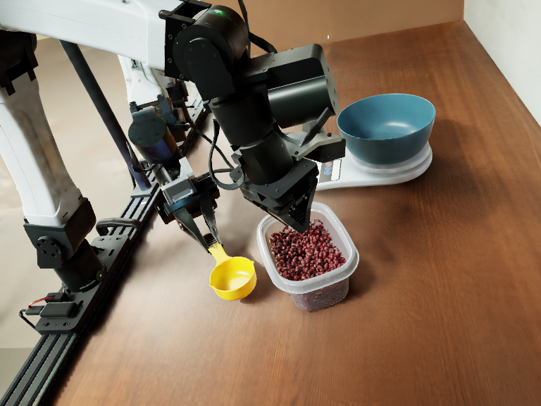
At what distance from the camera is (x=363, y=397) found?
1.551 ft

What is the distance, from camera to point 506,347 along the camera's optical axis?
481 millimetres

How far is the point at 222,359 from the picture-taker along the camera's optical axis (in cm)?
55.0

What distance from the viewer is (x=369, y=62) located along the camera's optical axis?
4.005 ft

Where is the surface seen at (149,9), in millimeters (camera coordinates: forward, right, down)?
(380, -107, -172)

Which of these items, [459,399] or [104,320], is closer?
[459,399]

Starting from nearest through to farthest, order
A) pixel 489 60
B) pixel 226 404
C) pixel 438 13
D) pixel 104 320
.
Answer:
pixel 226 404 < pixel 104 320 < pixel 489 60 < pixel 438 13

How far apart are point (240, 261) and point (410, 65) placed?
0.80m

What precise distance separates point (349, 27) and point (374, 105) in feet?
2.28

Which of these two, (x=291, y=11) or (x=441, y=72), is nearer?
(x=441, y=72)

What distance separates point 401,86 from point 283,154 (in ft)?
2.29

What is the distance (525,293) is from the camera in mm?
530

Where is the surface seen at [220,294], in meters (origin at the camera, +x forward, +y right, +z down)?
(0.583, -0.068, 0.125)

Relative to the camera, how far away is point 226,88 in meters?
0.40

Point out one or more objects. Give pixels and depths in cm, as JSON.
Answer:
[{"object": "blue bowl", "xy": [399, 137], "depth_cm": 68.1}, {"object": "yellow scoop", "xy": [237, 281], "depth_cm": 62.1}, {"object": "translucent plastic container", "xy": [331, 283], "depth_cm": 52.6}]

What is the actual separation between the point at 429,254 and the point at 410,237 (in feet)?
0.14

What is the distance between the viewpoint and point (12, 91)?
0.46 m

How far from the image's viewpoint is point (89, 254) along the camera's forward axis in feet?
2.14
